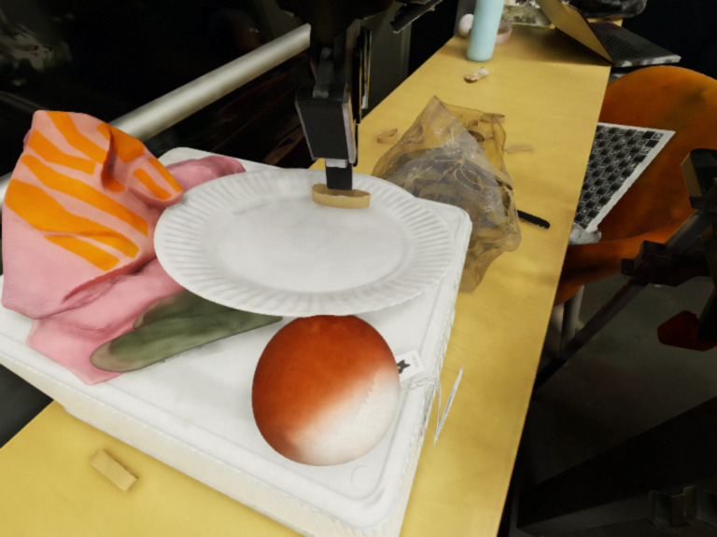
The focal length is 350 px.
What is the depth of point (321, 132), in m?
0.228
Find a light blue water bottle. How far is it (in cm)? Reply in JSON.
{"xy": [485, 16], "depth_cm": 89.8}
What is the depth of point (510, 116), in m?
0.780
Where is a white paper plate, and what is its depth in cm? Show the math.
Location: (353, 268)
Endpoints: (154, 242), (455, 242)
Span in the image = 455 - 154 = 301 px
Actual span ≈ 21.4 cm
Distance from the camera = focal length * actual span / span in the image = 350 * 21.4 / 301 = 24.9 cm
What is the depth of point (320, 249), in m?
0.273
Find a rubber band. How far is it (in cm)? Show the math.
Location: (354, 195)
Endpoints: (311, 192), (369, 202)
Span in the image = sqrt((369 - 311)^2 + (202 - 192)^2) = 59 px
Actual span ≈ 5.4 cm
Distance from the camera = focal length * actual span / span in the image = 350 * 5.4 / 59 = 32.0 cm
